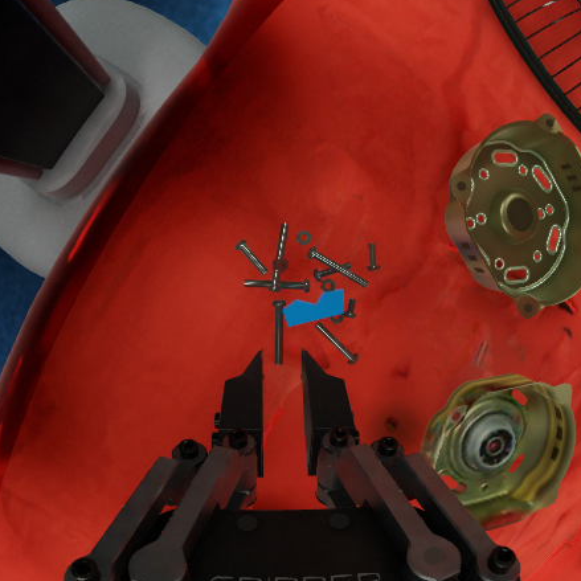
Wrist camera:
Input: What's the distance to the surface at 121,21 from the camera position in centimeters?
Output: It's 63.8 centimeters away.
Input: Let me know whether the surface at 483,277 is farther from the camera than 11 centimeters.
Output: yes
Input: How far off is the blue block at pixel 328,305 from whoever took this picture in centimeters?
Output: 18.0 centimeters from the camera.
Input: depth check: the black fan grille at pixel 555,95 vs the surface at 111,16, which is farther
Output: the surface at 111,16
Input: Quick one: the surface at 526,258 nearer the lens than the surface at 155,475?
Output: no
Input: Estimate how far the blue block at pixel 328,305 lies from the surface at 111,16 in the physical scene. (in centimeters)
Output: ~78.0 centimeters
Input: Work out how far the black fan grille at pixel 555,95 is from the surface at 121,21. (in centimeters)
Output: Just about 75.7 centimeters.
